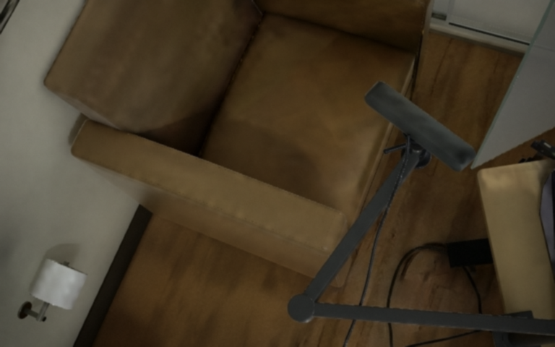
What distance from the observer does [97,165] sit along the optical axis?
1.500 metres

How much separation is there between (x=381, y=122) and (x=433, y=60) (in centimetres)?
67.2

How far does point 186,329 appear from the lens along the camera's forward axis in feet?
6.736

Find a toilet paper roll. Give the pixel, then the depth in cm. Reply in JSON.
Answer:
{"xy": [57, 283], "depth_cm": 157.9}

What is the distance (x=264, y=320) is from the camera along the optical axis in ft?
6.640

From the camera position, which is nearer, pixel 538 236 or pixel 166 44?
pixel 538 236

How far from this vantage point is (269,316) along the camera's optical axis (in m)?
2.026

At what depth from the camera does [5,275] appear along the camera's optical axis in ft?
4.965

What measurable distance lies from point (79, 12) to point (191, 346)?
45.05 inches

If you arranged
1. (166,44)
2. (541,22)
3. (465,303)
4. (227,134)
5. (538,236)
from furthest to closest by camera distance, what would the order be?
(465,303), (227,134), (166,44), (538,236), (541,22)

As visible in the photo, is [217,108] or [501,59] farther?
[501,59]

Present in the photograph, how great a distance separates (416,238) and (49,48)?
128.5 cm

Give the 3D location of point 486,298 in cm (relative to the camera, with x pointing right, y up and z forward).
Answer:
(67.2, -40.3, 194.2)

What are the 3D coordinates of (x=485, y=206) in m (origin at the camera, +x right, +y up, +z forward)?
(0.439, -0.069, 1.273)

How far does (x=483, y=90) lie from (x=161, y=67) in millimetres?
1207

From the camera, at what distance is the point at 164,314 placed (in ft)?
6.825

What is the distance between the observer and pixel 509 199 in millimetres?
1270

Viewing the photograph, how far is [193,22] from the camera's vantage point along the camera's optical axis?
157.8cm
